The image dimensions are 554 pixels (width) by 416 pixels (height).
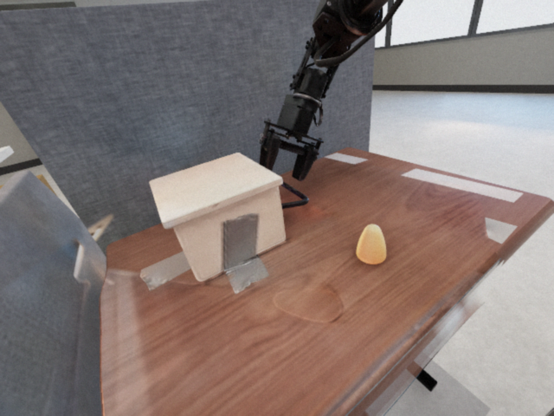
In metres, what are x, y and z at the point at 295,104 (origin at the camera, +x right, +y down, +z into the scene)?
(0.025, -0.139, 0.330)

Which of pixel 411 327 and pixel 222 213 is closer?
pixel 411 327

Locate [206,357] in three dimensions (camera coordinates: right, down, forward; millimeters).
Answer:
(-65, 137, 225)

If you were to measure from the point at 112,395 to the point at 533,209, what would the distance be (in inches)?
20.78

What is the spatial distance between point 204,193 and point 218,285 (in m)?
0.112

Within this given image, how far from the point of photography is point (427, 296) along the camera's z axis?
0.806 feet

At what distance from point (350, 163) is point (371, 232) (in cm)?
30.3

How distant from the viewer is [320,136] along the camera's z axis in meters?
0.583

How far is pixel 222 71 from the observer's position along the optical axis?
16.31 inches

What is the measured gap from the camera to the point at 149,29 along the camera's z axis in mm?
344

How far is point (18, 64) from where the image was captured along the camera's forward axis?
0.292 m

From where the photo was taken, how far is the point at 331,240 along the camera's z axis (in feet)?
1.107

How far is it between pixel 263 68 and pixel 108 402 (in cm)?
49.8

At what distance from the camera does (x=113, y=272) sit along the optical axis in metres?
0.345

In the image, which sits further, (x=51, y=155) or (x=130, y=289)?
(x=51, y=155)

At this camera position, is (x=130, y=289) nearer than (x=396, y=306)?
No

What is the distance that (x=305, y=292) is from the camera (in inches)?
10.66
